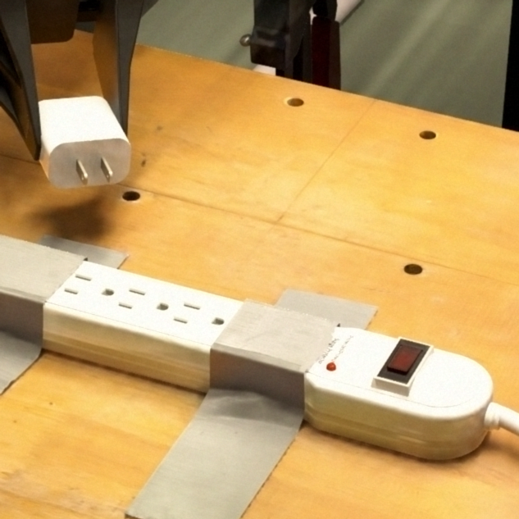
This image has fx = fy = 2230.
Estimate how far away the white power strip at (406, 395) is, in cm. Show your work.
True size ≈ 8.9 cm
Opposite edges: (307, 368), (499, 421)
Apparent size = √((499 − 307)² + (421 − 368)²) = 199 px
Distance from the camera = focal length × true size ÷ apparent size = 2230 × 8.9 ÷ 199 = 99.7 cm
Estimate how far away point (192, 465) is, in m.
0.99
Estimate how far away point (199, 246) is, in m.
1.14
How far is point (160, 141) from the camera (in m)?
1.22
